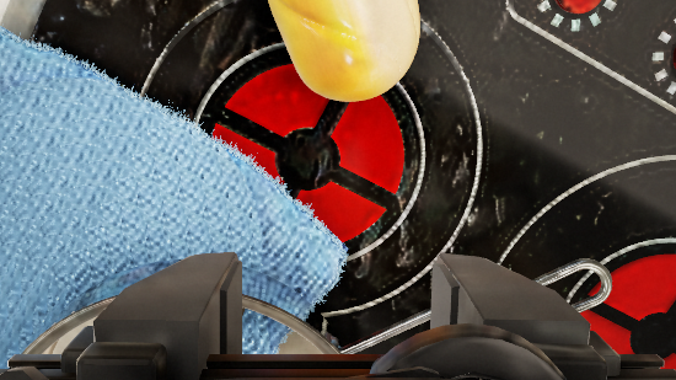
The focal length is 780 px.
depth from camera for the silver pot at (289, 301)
I'd say 19.5 centimetres.
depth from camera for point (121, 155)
I'd say 19.4 centimetres.
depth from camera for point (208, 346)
I'd say 12.0 centimetres.
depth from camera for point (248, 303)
I'd say 17.6 centimetres.
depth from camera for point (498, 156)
I'd say 20.6 centimetres.
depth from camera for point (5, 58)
I'd say 18.4 centimetres.
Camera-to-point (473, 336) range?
9.9 centimetres.
